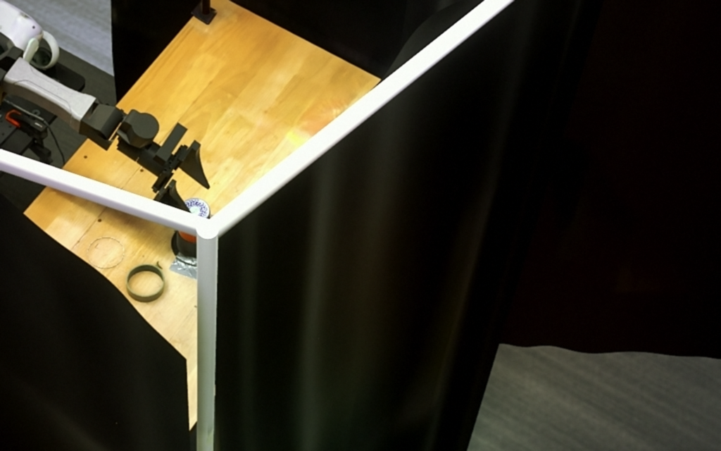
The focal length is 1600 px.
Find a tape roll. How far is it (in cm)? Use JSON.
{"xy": [147, 268], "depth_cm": 343.8}
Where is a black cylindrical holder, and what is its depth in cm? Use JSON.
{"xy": [177, 243], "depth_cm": 346.2}
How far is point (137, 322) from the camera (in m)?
2.028
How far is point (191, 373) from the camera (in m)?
3.323
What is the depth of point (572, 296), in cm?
416.2
